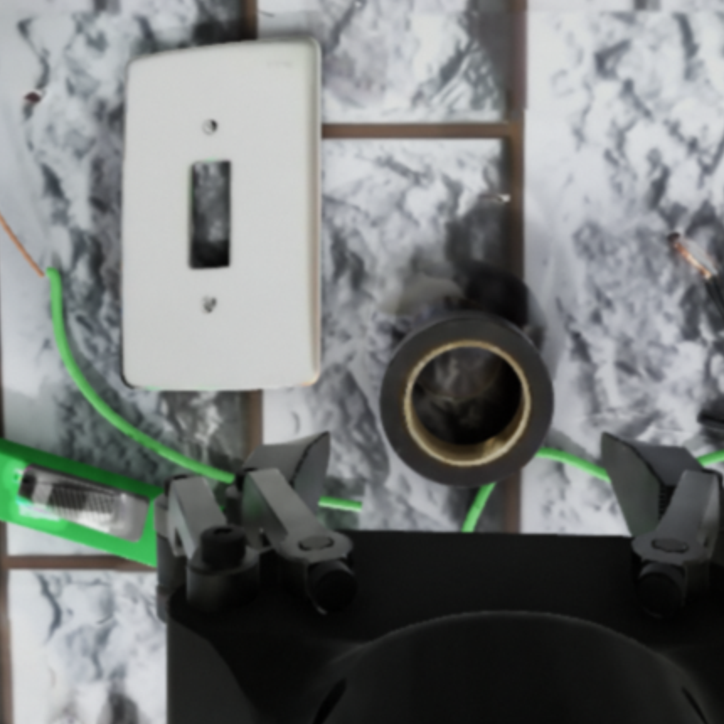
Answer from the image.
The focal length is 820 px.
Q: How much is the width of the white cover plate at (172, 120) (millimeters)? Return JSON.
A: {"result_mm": 68}
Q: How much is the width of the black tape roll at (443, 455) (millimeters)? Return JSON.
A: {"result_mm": 58}
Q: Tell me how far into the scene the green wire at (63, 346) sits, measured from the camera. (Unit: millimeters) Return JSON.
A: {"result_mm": 285}
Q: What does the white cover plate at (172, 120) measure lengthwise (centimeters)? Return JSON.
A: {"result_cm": 11.8}
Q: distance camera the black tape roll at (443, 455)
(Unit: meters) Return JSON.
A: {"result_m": 0.276}
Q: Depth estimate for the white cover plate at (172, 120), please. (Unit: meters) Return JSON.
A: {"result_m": 0.279}
